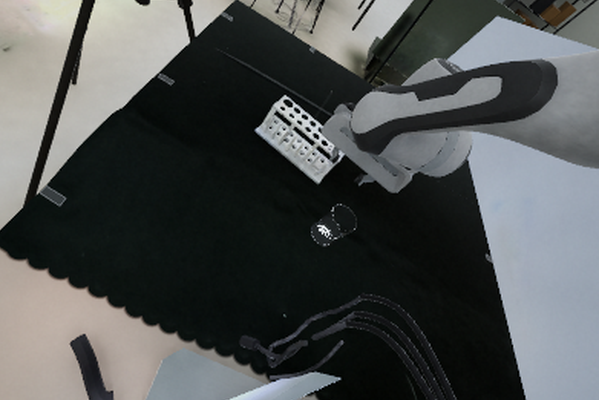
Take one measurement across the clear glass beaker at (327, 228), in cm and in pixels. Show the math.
Real size ≈ 11.5 cm
Opposite edges: (312, 238), (353, 212)
Size in pixels = √((353 - 312)² + (238 - 212)²) = 49 px
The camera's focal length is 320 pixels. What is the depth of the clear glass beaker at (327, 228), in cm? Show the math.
Depth = focal length × real size / size in pixels = 320 × 11.5 / 49 = 75.1 cm
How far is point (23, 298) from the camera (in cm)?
48.7
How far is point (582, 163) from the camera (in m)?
0.29
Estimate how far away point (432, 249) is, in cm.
94.6
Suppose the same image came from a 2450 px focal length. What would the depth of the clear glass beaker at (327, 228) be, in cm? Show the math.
Depth = focal length × real size / size in pixels = 2450 × 11.5 / 49 = 575.0 cm
